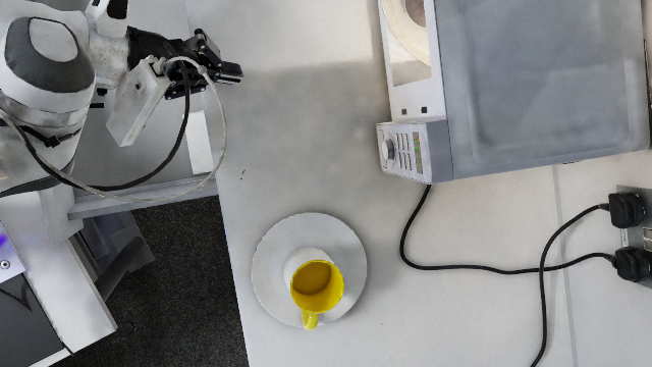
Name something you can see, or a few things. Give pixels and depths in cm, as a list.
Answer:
- black plug (638, 263): 82.6 cm
- power cord (545, 319): 102.6 cm
- mug (323, 294): 93.9 cm

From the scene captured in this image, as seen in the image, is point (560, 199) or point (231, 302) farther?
point (231, 302)

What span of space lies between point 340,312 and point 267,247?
16.3 cm

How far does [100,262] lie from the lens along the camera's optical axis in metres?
1.72

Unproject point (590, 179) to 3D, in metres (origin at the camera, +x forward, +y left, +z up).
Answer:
(0.930, -0.418, 0.006)

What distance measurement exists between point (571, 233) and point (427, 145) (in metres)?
0.44

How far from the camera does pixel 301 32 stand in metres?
0.93

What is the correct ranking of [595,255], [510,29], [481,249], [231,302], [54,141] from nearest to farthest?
[54,141] < [510,29] < [595,255] < [481,249] < [231,302]

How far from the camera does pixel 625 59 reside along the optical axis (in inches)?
29.54

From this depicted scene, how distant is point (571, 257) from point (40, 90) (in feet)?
2.84

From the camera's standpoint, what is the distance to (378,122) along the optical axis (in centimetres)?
96.3

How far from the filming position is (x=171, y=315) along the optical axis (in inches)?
71.99

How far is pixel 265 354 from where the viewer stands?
96.6cm

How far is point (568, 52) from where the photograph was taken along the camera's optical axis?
734mm

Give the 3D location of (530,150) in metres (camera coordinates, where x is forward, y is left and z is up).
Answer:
(0.737, -0.256, 0.042)

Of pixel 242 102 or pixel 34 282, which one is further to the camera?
pixel 34 282

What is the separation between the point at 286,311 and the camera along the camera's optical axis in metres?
0.95

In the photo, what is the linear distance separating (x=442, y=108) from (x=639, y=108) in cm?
26.3
